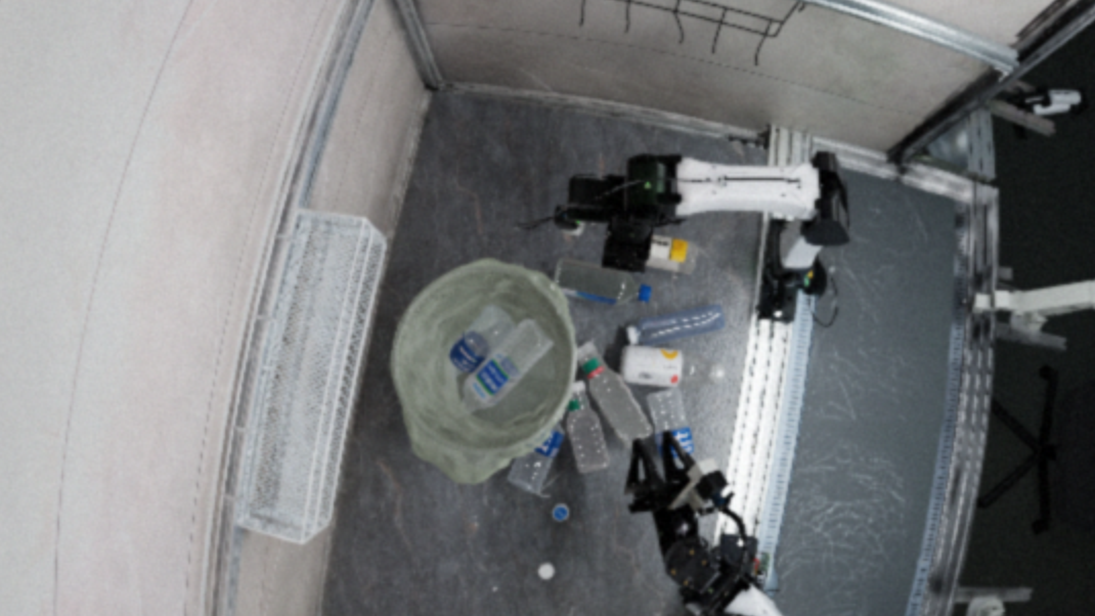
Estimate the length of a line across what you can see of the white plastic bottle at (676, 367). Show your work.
Real size ~ 17.7 cm
Edge pixels: (620, 362), (716, 372)
Size in the image = sqrt((716 - 620)**2 + (372 - 362)**2) = 97 px
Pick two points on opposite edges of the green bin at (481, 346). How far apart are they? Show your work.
Real size ~ 28.3 cm
Edge pixels: (460, 266), (512, 457)
Size in the image = sqrt((512 - 460)**2 + (457 - 266)**2) = 198 px
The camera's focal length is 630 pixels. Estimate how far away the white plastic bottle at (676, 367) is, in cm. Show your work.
Depth = focal length * real size / size in the image = 630 * 17.7 / 97 = 115.0 cm
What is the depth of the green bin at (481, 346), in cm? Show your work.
Depth = focal length * real size / size in the image = 630 * 28.3 / 198 = 90.0 cm
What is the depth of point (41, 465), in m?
0.389
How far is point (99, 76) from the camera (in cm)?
39.5
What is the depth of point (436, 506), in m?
1.119
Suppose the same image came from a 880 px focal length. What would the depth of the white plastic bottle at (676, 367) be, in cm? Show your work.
Depth = focal length * real size / size in the image = 880 * 17.7 / 97 = 160.6 cm
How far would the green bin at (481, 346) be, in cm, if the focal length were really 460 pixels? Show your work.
Depth = focal length * real size / size in the image = 460 * 28.3 / 198 = 65.7 cm
